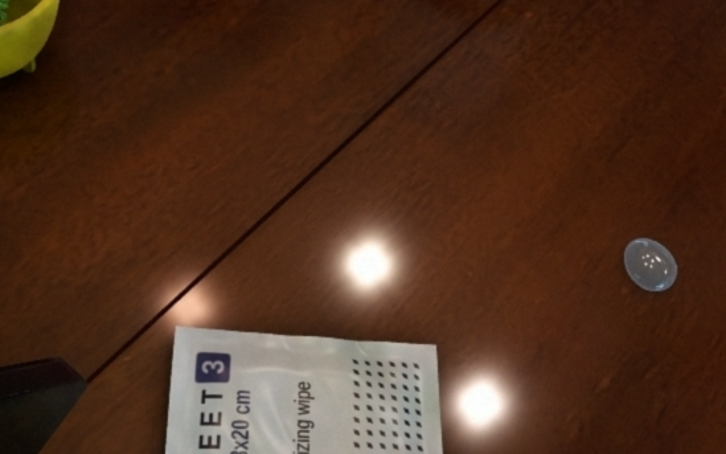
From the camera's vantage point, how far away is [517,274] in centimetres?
32.1

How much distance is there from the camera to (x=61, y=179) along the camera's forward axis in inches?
11.97

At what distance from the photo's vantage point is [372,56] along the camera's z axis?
1.166ft

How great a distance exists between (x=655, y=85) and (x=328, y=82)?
0.133m

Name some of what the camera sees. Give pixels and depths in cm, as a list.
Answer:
- white paper packet [254, 413]: 27.2 cm

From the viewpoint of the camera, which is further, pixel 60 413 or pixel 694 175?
pixel 694 175

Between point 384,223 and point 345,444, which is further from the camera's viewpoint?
point 384,223

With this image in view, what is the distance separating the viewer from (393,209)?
1.061ft

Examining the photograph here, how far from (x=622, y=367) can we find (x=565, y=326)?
0.074ft

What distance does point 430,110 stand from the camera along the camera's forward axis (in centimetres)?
34.8

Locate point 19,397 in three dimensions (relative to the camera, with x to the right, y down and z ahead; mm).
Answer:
(-55, 28, 157)

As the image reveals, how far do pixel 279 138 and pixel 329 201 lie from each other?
1.15 inches

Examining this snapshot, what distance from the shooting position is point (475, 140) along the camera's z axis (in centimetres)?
34.5

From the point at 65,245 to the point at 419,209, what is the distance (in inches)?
4.50

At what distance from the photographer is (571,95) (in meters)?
0.366

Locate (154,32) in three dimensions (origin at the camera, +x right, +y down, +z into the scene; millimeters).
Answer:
(-73, -68, 340)

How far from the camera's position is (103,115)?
319 mm

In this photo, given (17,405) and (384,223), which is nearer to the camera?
(17,405)
